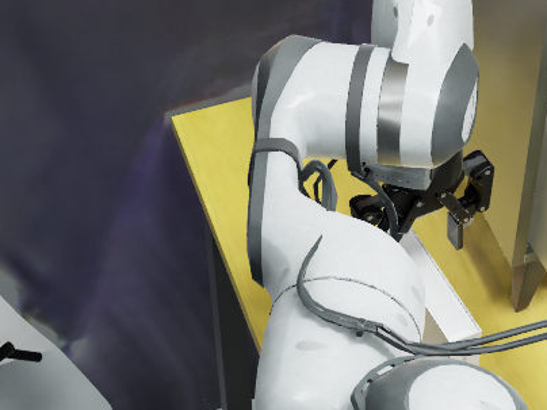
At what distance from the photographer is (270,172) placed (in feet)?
4.08

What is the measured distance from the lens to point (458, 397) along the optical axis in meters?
0.98

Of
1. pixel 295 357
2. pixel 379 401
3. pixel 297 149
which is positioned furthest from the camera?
pixel 297 149

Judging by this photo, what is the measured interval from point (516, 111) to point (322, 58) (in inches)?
14.88

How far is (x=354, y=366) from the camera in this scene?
107.2cm

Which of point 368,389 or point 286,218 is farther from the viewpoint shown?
point 286,218

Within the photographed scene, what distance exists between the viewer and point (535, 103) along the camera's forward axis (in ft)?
5.18

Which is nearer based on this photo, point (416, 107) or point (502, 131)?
point (416, 107)

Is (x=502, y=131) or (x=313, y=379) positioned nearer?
(x=313, y=379)

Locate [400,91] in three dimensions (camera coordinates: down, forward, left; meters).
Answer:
(-0.091, 1.297, -0.101)

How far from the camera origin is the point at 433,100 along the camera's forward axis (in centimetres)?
129.2

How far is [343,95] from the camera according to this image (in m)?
1.30

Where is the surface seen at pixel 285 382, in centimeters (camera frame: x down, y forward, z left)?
(11.7, 107.4, -0.8)

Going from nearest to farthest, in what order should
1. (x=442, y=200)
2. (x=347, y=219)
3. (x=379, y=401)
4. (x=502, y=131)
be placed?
(x=379, y=401)
(x=347, y=219)
(x=442, y=200)
(x=502, y=131)

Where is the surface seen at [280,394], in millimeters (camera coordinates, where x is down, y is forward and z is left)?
(125, 1072, -5)

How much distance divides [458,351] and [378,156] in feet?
0.95

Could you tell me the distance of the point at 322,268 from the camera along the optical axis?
113.3 cm

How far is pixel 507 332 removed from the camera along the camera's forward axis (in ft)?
3.51

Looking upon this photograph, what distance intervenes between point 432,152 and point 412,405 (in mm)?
363

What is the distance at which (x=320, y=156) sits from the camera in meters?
1.35

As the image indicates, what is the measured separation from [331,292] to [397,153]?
0.24 m

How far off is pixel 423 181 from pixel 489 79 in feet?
1.08

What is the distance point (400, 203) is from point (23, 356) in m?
1.10
